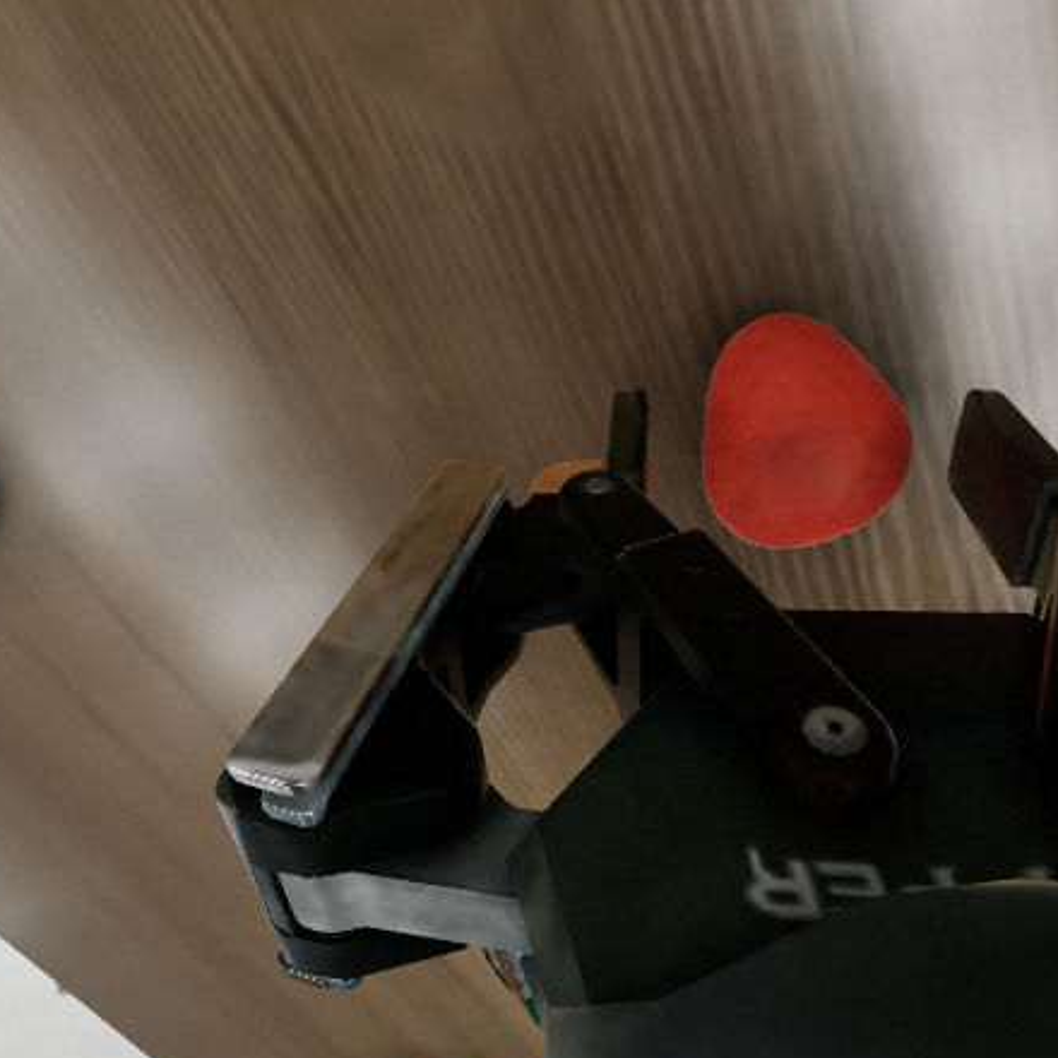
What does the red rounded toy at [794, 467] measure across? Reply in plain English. 39 millimeters or so.
